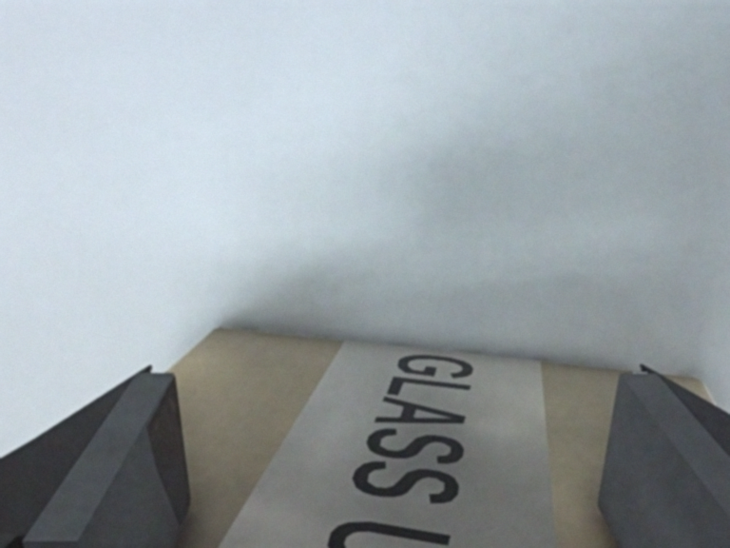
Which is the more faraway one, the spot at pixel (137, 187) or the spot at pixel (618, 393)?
spot at pixel (137, 187)
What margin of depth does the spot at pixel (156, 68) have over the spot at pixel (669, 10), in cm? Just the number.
3.1
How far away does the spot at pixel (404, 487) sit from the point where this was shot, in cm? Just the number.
11.5
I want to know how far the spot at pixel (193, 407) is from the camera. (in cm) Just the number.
14.3
